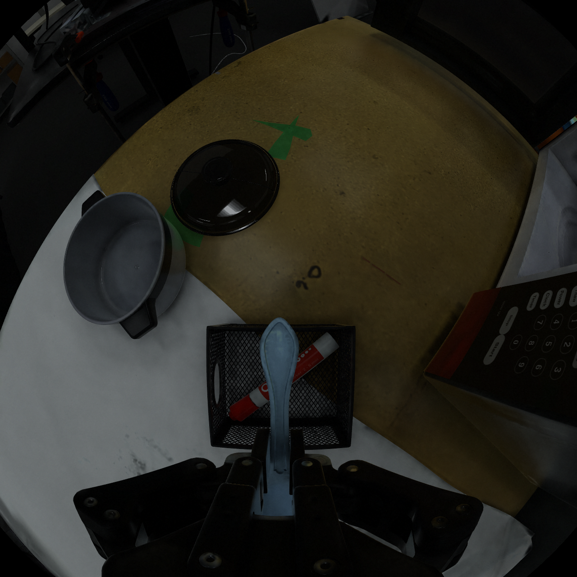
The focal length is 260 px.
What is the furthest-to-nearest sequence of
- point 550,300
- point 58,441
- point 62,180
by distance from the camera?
point 62,180
point 58,441
point 550,300

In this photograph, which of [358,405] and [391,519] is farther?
[358,405]

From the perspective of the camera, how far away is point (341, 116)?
276mm

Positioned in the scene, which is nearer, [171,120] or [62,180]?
[171,120]

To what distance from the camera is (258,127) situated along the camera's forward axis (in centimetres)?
27.2

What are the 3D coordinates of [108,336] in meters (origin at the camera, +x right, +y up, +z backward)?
(-0.203, -0.055, -0.239)

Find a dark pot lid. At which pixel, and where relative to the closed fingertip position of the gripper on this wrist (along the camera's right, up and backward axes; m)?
(237,195), offset (-0.046, 0.181, -0.110)

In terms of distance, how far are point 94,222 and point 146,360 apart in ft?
0.517

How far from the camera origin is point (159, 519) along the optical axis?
60 mm

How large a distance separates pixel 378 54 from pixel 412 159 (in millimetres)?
250

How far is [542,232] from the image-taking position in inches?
8.12

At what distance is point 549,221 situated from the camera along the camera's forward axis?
20.9 cm

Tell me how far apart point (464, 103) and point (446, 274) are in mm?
330

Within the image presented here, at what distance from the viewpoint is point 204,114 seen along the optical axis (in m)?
0.276

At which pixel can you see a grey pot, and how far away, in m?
(110, 242), 0.247 m

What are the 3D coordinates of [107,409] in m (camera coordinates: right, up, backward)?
(-0.214, -0.143, -0.228)

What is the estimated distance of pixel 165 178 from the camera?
0.263 meters

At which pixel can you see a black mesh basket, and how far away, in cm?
(343, 432), 19.4 cm

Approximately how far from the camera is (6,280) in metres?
0.851

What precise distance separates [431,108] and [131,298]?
0.481m
